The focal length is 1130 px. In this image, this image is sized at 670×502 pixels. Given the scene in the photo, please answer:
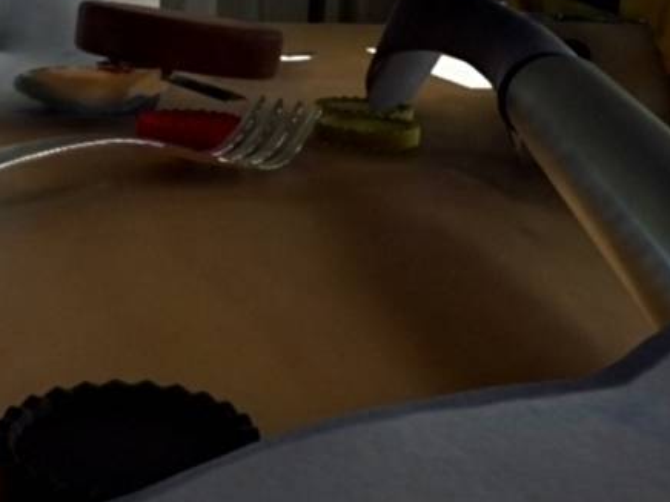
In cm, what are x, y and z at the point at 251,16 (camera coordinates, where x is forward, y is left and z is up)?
(139.8, 10.5, 29.0)

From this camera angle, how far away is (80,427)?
0.445 ft

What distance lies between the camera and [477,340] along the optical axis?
0.191 metres

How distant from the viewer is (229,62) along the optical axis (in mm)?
355

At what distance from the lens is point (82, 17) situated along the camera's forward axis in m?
0.358

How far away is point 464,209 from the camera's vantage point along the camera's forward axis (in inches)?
10.94

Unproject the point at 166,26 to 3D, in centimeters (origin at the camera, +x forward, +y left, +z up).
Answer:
(34.8, 5.2, 7.0)

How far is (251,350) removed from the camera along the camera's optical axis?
0.585 ft

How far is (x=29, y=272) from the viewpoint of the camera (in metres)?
0.207

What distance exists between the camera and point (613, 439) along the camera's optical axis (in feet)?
0.349

